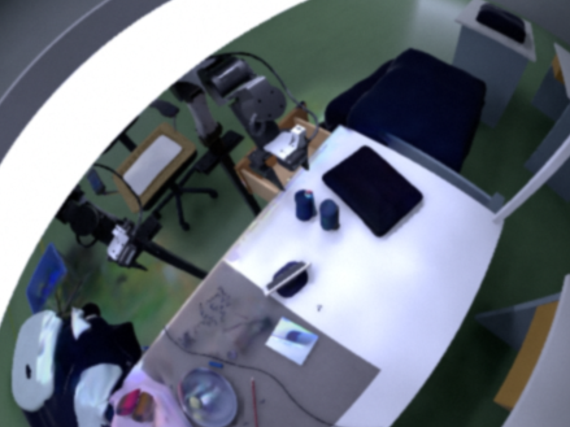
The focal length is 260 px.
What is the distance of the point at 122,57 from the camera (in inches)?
8.90

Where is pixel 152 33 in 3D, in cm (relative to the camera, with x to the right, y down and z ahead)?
(-16.2, -22.4, 23.5)

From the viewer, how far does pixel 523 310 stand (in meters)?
0.656

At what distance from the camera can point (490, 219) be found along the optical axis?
0.565 metres

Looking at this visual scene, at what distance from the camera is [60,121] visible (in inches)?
8.03

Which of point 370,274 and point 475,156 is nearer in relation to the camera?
point 370,274

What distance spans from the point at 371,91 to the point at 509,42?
4.220 feet

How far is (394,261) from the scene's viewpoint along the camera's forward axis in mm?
578

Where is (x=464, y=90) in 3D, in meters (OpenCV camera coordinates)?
(0.746, -0.528, 0.816)

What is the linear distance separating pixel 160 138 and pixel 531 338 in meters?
1.985

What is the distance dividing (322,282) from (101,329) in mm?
736

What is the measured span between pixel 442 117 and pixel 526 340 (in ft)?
2.769

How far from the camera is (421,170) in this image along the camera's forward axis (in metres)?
0.670

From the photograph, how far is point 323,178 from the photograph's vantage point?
687mm

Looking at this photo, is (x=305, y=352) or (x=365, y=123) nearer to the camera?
(x=305, y=352)

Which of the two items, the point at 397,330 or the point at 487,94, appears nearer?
the point at 397,330

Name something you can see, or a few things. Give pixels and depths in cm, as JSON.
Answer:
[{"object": "grey table mat", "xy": [336, 380], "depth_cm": 48.1}, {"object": "shallow round dish", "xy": [209, 386], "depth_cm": 51.5}, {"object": "black rounded rectangular slab", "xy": [362, 177], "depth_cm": 66.3}]

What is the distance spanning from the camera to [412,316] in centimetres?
51.3
